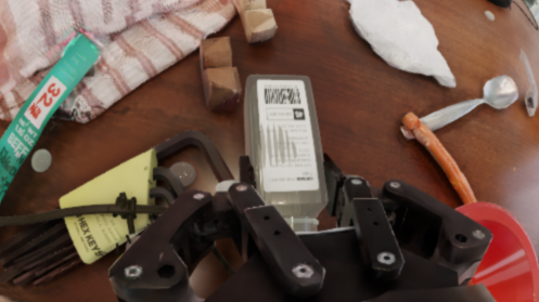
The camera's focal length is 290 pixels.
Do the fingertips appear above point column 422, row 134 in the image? No
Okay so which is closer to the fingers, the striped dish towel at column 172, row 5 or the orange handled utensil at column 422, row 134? The orange handled utensil
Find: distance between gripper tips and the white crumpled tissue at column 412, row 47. 194mm
